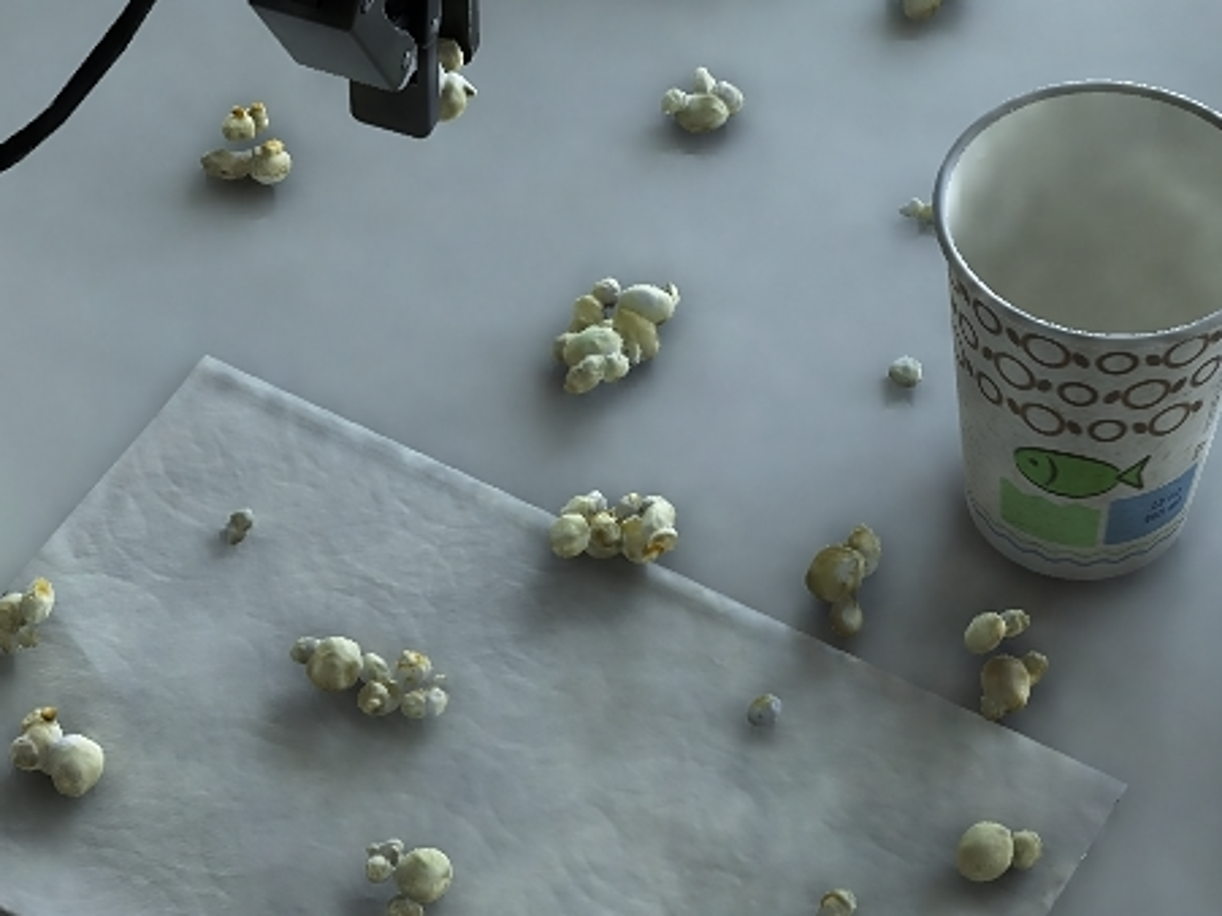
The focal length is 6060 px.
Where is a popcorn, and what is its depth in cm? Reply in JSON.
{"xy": [648, 521], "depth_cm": 157.5}
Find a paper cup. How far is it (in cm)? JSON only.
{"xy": [1133, 226], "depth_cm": 157.9}
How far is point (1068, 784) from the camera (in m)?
1.544
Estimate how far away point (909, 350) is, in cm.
163.8
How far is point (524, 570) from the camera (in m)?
1.581
